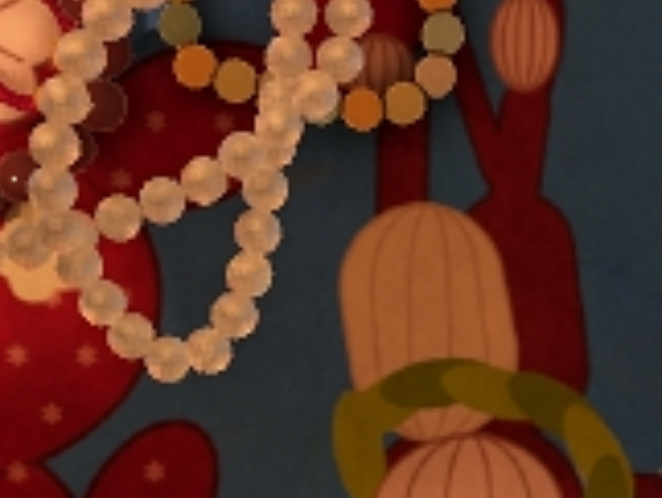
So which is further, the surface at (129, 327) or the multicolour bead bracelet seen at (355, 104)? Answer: the multicolour bead bracelet seen at (355, 104)
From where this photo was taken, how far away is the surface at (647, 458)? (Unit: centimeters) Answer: about 28.0 cm
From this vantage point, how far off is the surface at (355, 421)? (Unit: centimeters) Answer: about 27.5 cm
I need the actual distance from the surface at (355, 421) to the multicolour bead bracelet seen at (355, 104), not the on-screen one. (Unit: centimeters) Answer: about 7.1 cm
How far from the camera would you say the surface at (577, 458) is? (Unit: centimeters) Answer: about 27.9 cm
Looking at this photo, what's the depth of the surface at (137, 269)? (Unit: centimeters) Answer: about 27.2 cm
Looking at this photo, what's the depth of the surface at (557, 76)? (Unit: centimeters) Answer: about 27.9 cm
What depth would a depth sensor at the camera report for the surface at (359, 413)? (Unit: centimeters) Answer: about 27.5 cm
